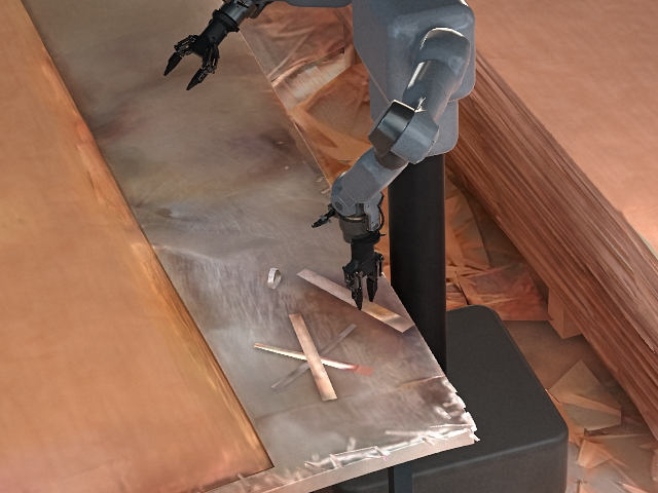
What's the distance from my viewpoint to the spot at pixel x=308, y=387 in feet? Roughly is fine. In this image, the depth of the spot at pixel x=308, y=387 is roughly 14 ft.
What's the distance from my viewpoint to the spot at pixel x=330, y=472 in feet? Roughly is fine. In this image, the depth of the spot at pixel x=330, y=472 is roughly 14 ft.
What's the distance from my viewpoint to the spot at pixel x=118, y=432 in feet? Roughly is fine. In this image, the depth of the spot at pixel x=118, y=432 is roughly 14 ft.
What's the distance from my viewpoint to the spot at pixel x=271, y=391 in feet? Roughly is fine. In this image, the depth of the spot at pixel x=271, y=391 is roughly 14 ft.
